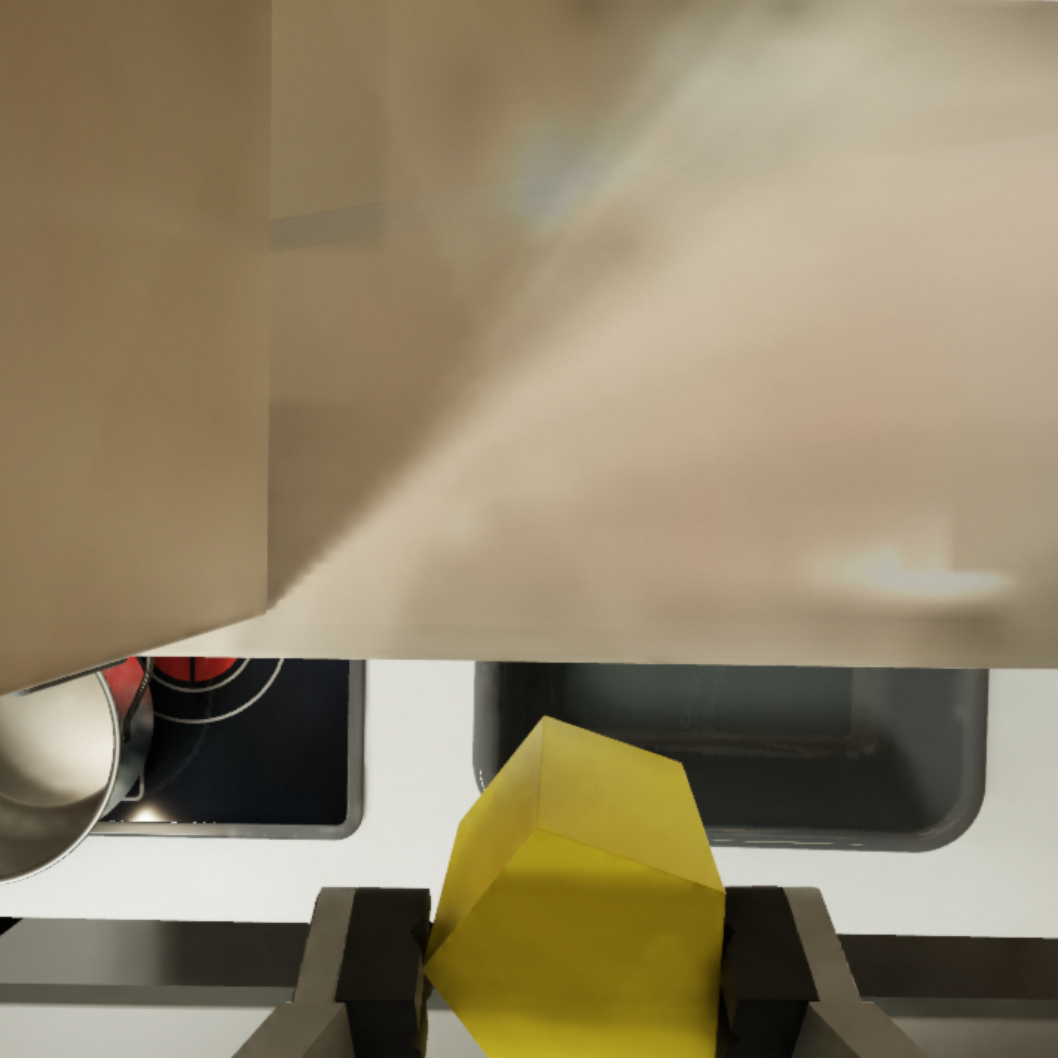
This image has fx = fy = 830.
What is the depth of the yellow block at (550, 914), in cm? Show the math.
Physical size ≈ 3.9 cm
Endpoints: (437, 907), (723, 925)
Size in the image = sqrt((723 - 437)^2 + (925 - 907)^2) = 287 px
Depth = focal length * physical size / size in the image = 830 * 3.9 / 287 = 11.3 cm
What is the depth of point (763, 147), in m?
0.131
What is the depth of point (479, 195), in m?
0.132
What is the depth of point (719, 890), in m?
0.103
